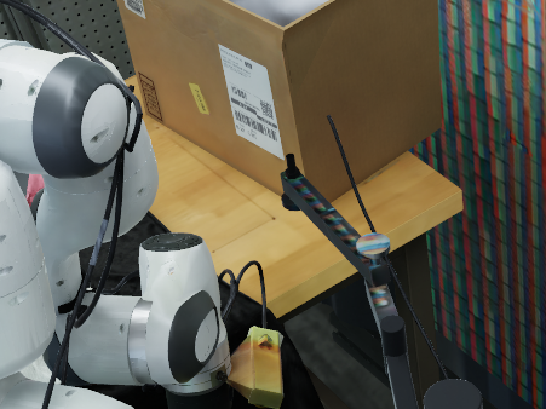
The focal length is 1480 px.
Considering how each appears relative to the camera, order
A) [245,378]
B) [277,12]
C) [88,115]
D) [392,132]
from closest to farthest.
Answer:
[88,115]
[245,378]
[277,12]
[392,132]

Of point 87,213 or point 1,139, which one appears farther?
point 87,213

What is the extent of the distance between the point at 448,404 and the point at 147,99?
1.480 meters

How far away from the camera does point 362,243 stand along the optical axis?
146.9 cm

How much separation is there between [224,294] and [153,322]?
38.8 cm

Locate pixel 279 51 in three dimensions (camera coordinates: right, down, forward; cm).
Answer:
(0.8, -19.5, 187.9)

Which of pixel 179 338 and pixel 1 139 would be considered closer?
pixel 1 139

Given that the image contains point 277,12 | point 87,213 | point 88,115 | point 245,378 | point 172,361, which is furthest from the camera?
point 277,12

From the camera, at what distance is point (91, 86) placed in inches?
48.43

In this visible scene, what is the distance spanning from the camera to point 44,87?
122.6 cm

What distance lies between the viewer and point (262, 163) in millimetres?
2079

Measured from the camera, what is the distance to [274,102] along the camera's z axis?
1.959 meters

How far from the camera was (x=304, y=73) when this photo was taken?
75.40 inches

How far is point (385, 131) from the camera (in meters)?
2.075

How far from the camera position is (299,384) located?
6.575ft

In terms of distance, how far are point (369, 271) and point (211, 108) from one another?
68.7cm

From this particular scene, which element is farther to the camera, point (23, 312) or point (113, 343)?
point (113, 343)

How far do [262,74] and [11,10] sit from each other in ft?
3.047

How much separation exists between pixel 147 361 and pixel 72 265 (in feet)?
0.420

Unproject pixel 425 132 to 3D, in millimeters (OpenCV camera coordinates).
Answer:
(221, -104, 2140)

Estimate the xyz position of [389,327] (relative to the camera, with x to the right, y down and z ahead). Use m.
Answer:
(0.111, 0.117, 1.415)

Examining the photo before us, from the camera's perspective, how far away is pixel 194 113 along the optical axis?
7.080 feet

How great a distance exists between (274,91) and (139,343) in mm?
508
